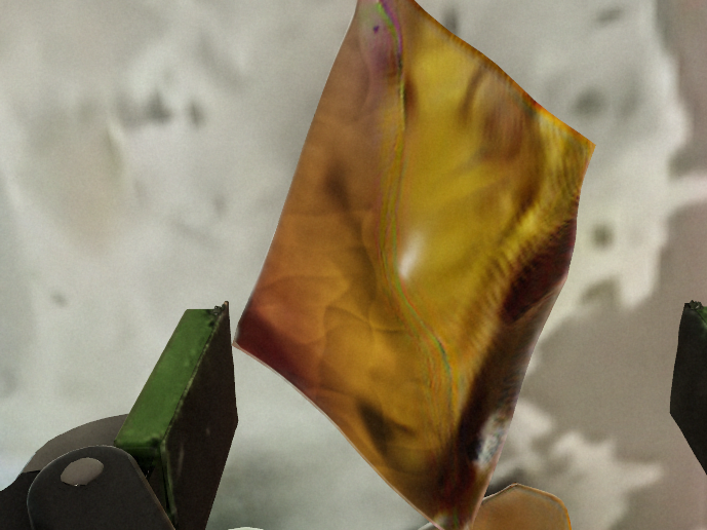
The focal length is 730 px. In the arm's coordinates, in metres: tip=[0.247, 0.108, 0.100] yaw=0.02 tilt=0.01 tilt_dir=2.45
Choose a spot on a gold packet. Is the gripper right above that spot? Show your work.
Gold packet: at (431, 305)
Where the gripper would land: (446, 292)
Offset right in the image ≈ -0.003 m
Offset up in the image ≈ -0.003 m
Image right, in the arm's axes = (cos(yaw), sin(yaw)) = (cos(0.02), sin(0.02)) = (1.000, 0.020)
Image up, in the arm's axes = (-sin(yaw), cos(yaw)) = (-0.020, 1.000)
Move = offset right * image right + offset up * image up = -0.003 * (1.000, 0.020) + (-0.003) * (-0.020, 1.000) = (-0.003, -0.003) m
Target = tip + move = (0.247, 0.108) + (-0.003, -0.003) = (0.244, 0.105) m
Length of the move = sqrt((-0.003)^2 + (-0.003)^2) = 0.004 m
Lined up (within 0.02 m)? 0.004 < 0.02, so yes
